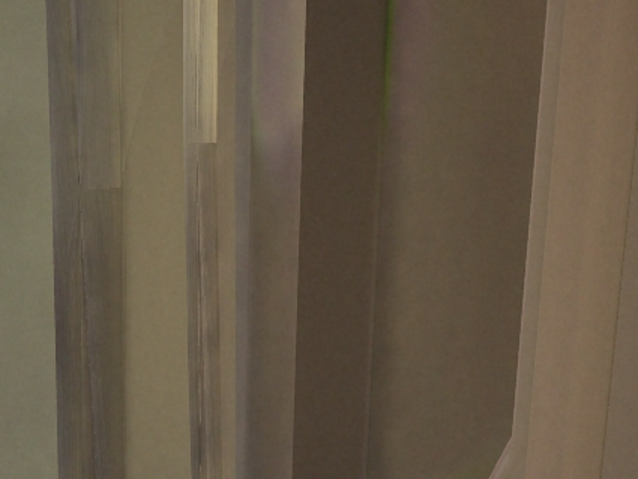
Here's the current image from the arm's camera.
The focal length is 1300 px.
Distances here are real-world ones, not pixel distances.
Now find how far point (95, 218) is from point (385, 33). 33 mm
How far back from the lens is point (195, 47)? 85 mm
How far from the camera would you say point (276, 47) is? 97 mm
